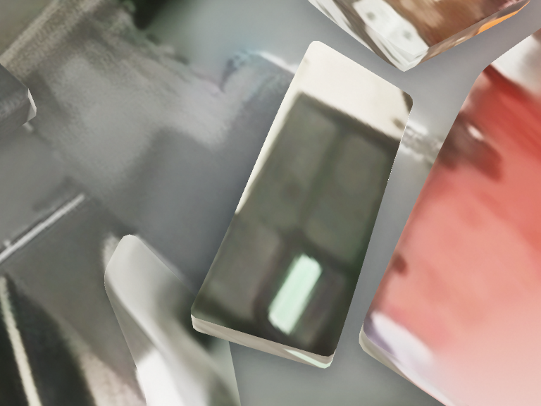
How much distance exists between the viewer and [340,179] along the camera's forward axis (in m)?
0.415

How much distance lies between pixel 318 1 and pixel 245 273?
114mm

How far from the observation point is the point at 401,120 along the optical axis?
1.385ft

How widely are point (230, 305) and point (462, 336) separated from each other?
0.264 ft

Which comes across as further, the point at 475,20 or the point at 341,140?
the point at 475,20

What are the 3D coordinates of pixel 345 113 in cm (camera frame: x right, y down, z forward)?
(2.7, -3.3, 42.2)

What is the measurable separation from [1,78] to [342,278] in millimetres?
147

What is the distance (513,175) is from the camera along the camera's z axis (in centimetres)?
41.5

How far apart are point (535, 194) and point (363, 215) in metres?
0.062

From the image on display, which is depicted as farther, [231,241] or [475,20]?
[475,20]

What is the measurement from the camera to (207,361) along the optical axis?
41.9cm

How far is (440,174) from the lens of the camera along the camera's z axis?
41.4 centimetres

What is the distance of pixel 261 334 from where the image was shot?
0.399 m

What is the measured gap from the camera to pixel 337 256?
0.408 meters

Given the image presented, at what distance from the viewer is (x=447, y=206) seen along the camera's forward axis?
1.346ft

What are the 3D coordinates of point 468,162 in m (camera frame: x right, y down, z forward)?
(0.071, -0.015, 0.415)

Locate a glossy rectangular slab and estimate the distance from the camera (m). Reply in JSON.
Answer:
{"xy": [334, 108], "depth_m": 0.422}
